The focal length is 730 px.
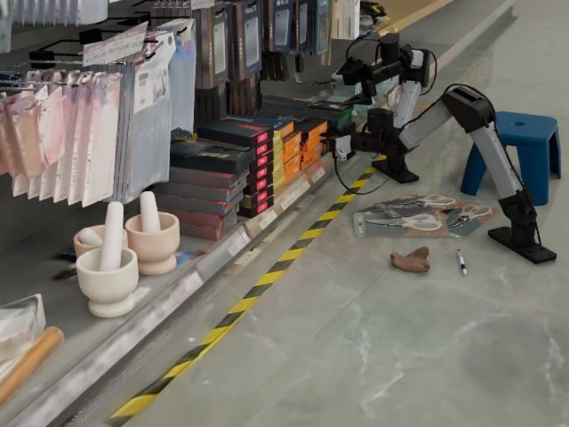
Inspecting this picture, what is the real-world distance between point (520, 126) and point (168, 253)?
125.8 centimetres

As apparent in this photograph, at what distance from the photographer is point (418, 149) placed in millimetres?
2682

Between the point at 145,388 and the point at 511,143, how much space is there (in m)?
1.347

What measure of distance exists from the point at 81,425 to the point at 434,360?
703 millimetres

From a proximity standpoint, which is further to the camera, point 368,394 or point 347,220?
point 347,220

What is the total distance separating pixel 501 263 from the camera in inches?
73.54

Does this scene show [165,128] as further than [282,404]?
Yes

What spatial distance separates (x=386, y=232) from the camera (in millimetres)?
2032

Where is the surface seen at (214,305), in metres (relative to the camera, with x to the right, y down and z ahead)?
(-0.163, 0.215, 1.701)

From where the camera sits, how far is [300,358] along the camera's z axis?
150.6 cm

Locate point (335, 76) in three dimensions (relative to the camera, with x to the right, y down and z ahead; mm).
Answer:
(200, -539, 2852)

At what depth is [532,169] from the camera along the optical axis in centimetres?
217.4

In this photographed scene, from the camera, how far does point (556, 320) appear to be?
63.81 inches

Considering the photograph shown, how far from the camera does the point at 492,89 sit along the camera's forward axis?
346.0 centimetres

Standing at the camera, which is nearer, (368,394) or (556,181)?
(368,394)

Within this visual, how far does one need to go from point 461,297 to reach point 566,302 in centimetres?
23.9

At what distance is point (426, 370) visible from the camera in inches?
57.53
